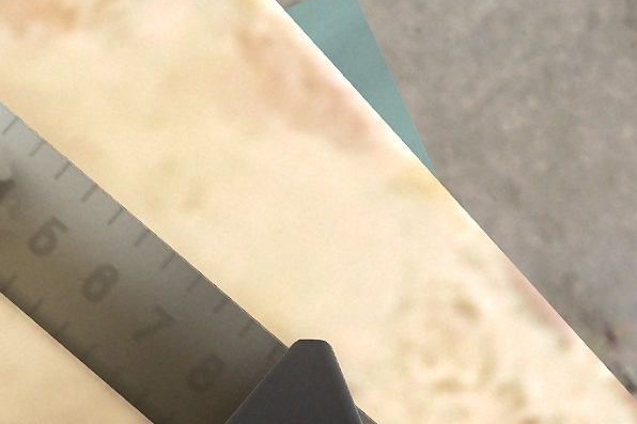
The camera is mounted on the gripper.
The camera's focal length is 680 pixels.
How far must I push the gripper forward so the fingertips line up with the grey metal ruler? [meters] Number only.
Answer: 0.014
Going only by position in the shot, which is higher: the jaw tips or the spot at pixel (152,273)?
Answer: the spot at pixel (152,273)
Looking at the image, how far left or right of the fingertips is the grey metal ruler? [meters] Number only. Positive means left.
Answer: 0.042
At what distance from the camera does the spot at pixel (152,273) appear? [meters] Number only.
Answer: 0.098
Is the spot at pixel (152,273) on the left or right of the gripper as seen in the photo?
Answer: left
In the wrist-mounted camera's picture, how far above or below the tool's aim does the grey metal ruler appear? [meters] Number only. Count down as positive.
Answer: -0.014
